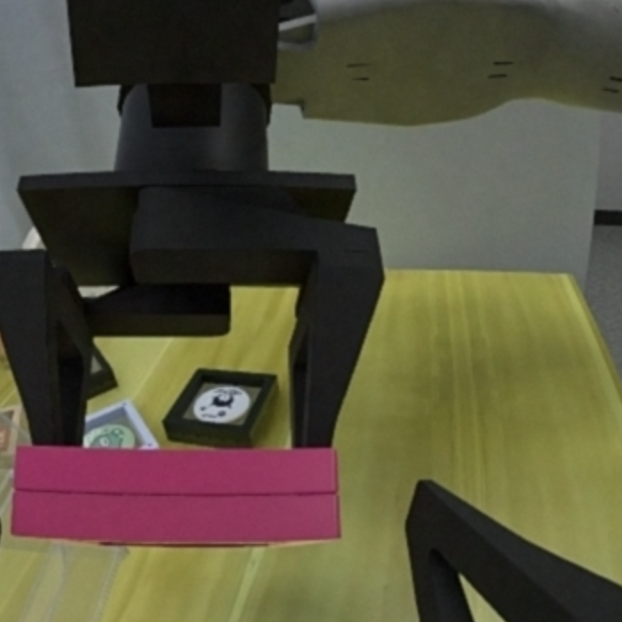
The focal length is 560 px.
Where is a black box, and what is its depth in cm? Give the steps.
Location: (199, 418)
Endpoints: (172, 405), (271, 413)
Apparent span = √((271 - 172)² + (413 - 405)²) = 99 px
Actual span ≈ 7.3 cm
Depth = focal length × actual span / apparent span = 560 × 7.3 / 99 = 41.3 cm
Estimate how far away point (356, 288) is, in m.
0.15
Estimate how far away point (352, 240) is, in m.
0.15
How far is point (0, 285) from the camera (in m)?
0.14
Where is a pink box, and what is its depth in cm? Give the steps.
Location: (285, 505)
Endpoints: (175, 547), (176, 449)
Apparent span = √((176 - 175)² + (547 - 449)²) = 98 px
Actual span ≈ 2.0 cm
Depth = focal length × actual span / apparent span = 560 × 2.0 / 98 = 11.4 cm
